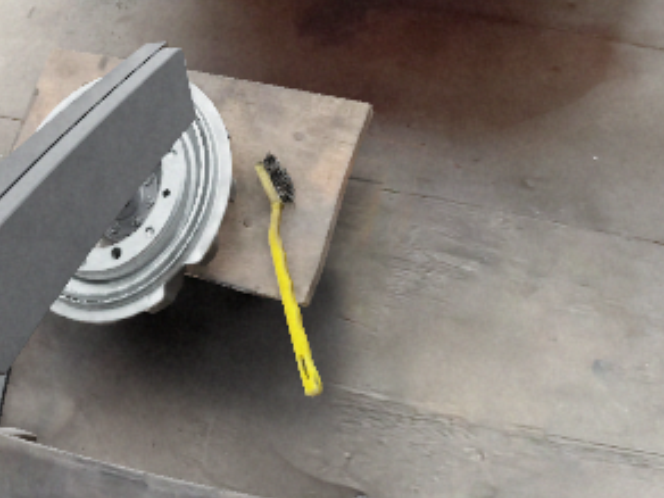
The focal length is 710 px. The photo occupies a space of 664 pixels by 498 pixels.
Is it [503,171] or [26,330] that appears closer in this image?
[26,330]

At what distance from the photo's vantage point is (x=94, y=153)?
78mm

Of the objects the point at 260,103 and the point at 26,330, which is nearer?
the point at 26,330

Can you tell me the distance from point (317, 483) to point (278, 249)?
8.00 inches

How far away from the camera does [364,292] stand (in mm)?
609

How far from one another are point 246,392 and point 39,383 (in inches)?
8.97

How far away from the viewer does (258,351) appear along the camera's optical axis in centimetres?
62.1

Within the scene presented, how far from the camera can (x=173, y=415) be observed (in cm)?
62.7

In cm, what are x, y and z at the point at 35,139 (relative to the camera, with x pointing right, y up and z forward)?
(-3.4, 1.2, 7.6)

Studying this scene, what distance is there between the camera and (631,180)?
0.573 meters

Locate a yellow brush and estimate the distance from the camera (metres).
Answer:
[276, 185], 0.551 metres

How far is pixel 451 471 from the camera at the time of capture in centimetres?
55.6

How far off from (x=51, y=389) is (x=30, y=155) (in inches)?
25.98

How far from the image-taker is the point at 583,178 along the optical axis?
1.918 ft

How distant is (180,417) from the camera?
62.5 centimetres

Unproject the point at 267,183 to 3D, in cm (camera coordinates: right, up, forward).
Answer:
(-5.1, 5.1, 55.3)

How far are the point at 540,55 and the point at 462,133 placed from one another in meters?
0.106
